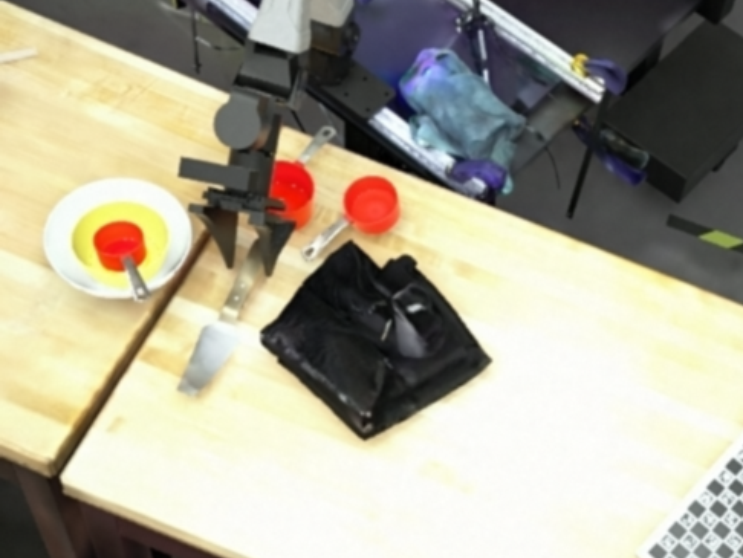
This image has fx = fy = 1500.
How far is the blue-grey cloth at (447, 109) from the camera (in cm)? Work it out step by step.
Real span ~ 20.2 cm
Edge pixels: (406, 73), (510, 163)
Span in the image = sqrt((510 - 406)**2 + (163 - 73)**2) = 138 px
Distance = focal length * real span / span in the image = 1500 * 20.2 / 138 = 219.6 cm
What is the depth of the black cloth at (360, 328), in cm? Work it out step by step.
Real span ~ 22.6 cm
Edge pixels: (313, 271), (424, 407)
Span in the image = sqrt((424 - 313)**2 + (407 - 271)**2) = 176 px
Distance = focal length * real span / span in the image = 1500 * 22.6 / 176 = 192.6 cm
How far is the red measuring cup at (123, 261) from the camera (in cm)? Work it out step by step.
Real span ~ 5.5 cm
Edge pixels: (99, 264), (145, 259)
Span in the image = sqrt((145 - 99)**2 + (264 - 259)**2) = 46 px
Distance = focal length * real span / span in the image = 1500 * 5.5 / 46 = 179.3 cm
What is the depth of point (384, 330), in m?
1.877
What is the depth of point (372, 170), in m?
2.060
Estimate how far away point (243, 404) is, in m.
1.859
